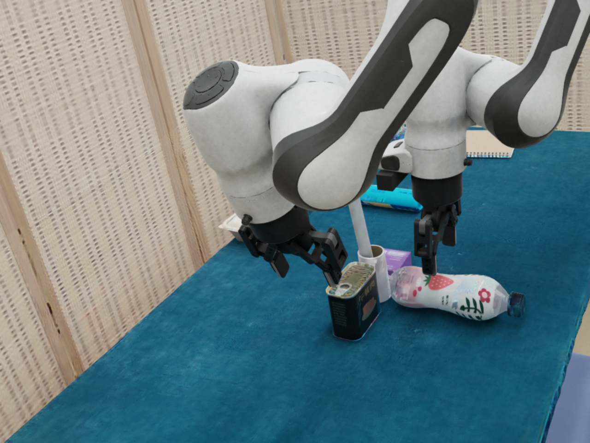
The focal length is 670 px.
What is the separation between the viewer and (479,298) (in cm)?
102.3

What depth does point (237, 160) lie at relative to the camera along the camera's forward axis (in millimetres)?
703

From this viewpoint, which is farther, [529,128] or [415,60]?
[529,128]

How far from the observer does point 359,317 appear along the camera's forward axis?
3.448 feet

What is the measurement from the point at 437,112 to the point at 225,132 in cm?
35.4

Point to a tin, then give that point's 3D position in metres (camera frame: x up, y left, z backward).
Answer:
(361,319), at (-0.155, -0.105, -1.058)

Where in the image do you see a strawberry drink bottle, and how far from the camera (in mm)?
[442,294], 1057 mm

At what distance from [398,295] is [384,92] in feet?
1.860

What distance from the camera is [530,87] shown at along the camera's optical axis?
0.839 m

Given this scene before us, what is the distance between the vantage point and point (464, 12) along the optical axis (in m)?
0.560

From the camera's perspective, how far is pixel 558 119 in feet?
2.839

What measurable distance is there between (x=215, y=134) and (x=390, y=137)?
7.11 inches

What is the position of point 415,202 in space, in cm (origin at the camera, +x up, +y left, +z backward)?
(4.0, -25.0, -138.4)

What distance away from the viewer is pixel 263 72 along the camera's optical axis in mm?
683

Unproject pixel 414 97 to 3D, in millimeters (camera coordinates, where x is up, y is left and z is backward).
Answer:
(111, -107, -598)

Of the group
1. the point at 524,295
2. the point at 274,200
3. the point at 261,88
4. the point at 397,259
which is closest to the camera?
the point at 261,88

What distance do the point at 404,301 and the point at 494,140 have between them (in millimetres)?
722

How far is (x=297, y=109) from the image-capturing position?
65.2 cm

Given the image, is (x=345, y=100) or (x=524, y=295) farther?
(x=524, y=295)

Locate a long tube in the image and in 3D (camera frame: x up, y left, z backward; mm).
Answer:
(354,211), at (16, -96, -1080)
